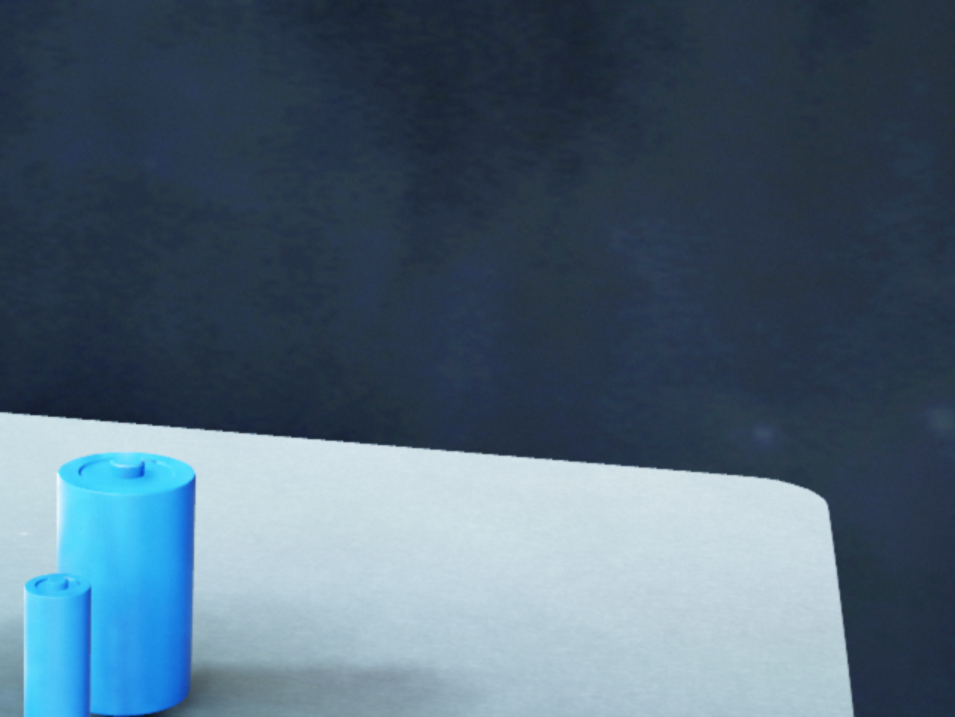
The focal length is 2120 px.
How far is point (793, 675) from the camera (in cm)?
57.1
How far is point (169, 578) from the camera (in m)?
0.518
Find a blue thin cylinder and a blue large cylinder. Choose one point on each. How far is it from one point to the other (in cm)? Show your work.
Blue thin cylinder: pixel (55, 681), depth ≈ 46.7 cm
Blue large cylinder: pixel (99, 511), depth ≈ 50.9 cm
Difference in the image plane ≈ 3.5 cm
Depth difference = 50.9 − 46.7 = 4.2 cm
Distance = √(difference in the image plane² + depth difference²) = √(3.5² + 4.2²) = 5.5 cm
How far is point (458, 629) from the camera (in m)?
0.590
